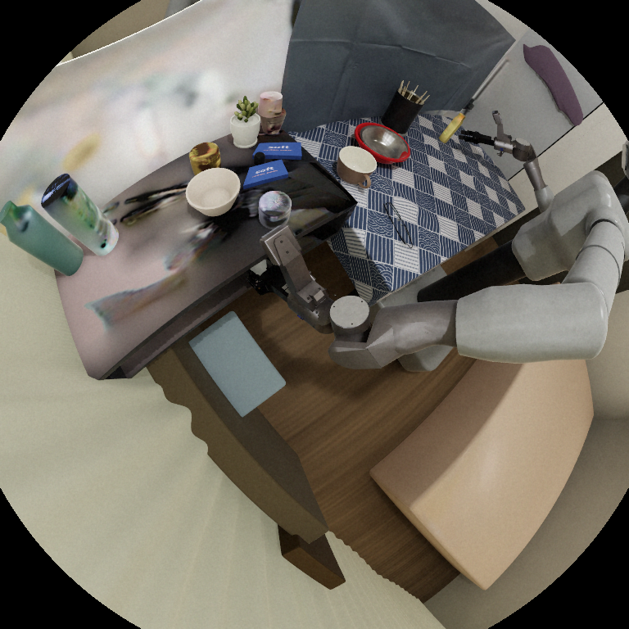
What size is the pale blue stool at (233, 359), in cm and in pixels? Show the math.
Physical size ≈ 29.5 cm
Opposite edges: (209, 326), (264, 401)
Apparent size = √((264 − 209)² + (401 − 326)²) = 93 px
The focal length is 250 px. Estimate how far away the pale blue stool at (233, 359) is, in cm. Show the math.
Depth = focal length × physical size / apparent size = 250 × 29.5 / 93 = 79.3 cm
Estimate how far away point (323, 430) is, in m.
1.175
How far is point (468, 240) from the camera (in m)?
0.649
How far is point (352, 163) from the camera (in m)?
0.610
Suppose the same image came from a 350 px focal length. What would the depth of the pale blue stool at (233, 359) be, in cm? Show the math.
Depth = focal length × physical size / apparent size = 350 × 29.5 / 93 = 111.0 cm
